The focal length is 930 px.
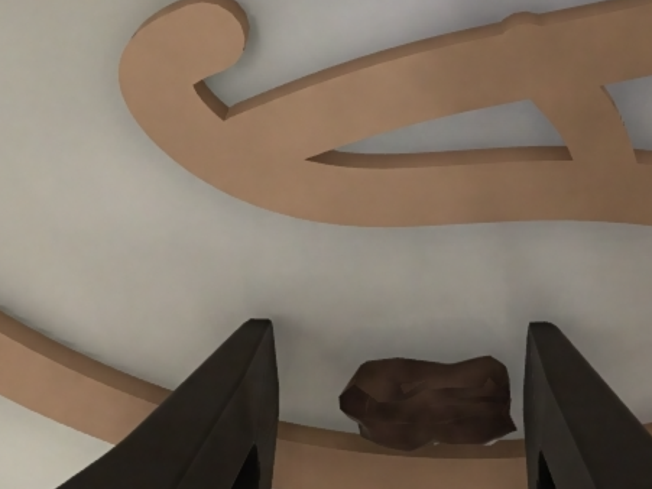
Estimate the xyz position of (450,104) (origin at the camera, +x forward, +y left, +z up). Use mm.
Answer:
(92, -12, 14)

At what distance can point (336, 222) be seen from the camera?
10.2 centimetres

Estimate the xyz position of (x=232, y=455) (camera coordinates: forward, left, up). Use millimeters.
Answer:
(95, 9, -20)

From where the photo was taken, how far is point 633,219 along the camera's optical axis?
0.10 metres

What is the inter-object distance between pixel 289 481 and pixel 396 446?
0.02 m

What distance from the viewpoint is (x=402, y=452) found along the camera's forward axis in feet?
0.41

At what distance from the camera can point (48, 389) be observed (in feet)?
0.40

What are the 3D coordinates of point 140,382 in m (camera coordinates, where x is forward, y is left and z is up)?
(0.123, 0.023, -0.017)

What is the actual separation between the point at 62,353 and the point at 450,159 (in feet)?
0.18

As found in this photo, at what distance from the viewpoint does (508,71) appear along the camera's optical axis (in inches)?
3.52

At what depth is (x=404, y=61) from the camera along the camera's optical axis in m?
0.09

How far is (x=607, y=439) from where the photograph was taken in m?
0.08

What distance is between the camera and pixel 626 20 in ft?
0.28

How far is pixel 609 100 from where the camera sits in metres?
0.09
